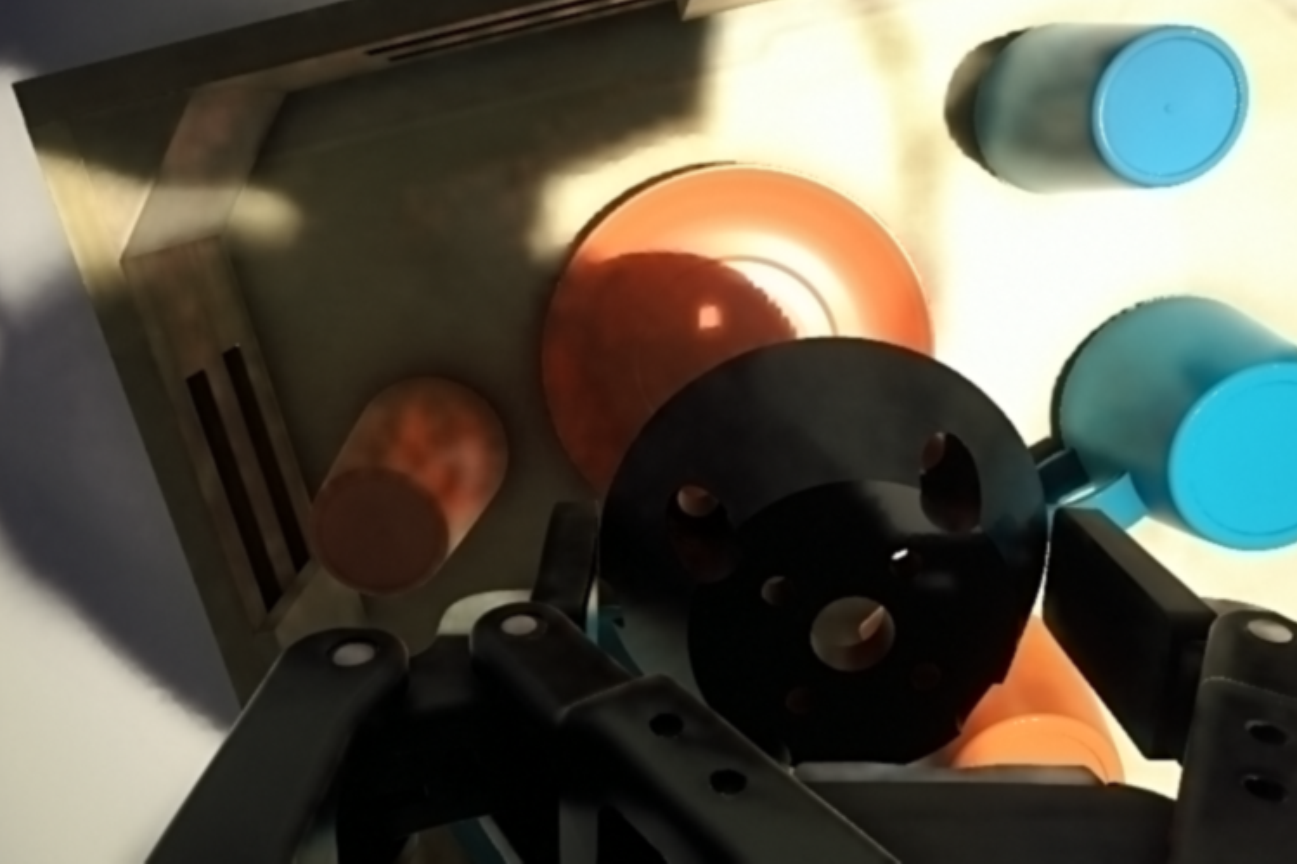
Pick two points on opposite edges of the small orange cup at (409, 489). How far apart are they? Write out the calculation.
Real span ≈ 3.4 cm
Opposite edges: (343, 445), (468, 528)
Apparent span = √((468 - 343)² + (528 - 445)²) = 150 px
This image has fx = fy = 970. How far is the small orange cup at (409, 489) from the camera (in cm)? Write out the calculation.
Depth = focal length × real span / apparent span = 970 × 3.4 / 150 = 22.0 cm
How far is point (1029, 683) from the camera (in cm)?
24.0
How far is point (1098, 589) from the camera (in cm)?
14.3
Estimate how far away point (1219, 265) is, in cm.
24.9
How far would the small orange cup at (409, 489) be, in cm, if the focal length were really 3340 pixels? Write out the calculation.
Depth = focal length × real span / apparent span = 3340 × 3.4 / 150 = 75.7 cm
